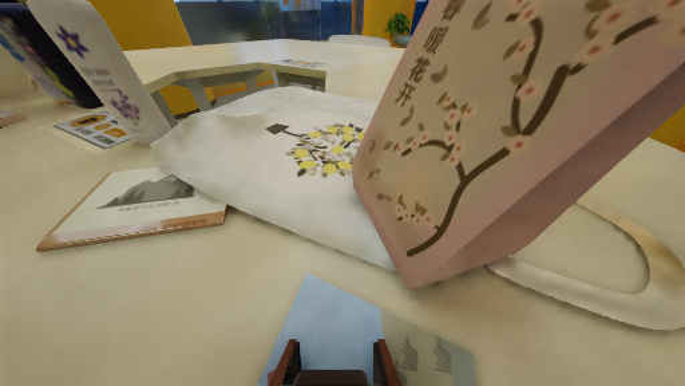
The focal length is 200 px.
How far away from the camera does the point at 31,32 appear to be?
1.202 ft

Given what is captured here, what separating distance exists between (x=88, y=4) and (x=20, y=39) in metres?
0.333

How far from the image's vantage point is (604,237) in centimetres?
21.0

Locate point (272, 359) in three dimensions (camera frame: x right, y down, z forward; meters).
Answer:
(-0.048, 0.114, 0.136)

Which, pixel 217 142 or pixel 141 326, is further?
pixel 217 142

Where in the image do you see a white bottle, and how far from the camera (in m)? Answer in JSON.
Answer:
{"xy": [67, 20], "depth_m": 0.234}

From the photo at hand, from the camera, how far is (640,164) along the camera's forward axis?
0.306m

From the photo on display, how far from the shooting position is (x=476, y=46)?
121mm

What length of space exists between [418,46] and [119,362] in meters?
0.321

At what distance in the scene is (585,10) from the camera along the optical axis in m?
0.083

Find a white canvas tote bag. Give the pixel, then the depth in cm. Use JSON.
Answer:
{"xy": [312, 140], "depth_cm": 34.7}

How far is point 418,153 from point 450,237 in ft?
0.215

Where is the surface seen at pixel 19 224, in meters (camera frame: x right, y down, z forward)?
(-0.361, 0.035, 0.223)

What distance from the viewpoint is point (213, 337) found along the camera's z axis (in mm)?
148

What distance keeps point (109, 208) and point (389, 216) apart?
1.031 feet

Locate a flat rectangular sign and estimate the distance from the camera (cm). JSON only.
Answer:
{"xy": [98, 133], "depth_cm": 37.5}

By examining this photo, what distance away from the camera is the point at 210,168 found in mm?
263

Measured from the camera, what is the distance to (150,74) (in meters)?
0.681

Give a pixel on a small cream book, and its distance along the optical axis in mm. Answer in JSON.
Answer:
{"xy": [141, 204], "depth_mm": 233}

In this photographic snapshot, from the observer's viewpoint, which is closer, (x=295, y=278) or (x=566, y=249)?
(x=295, y=278)
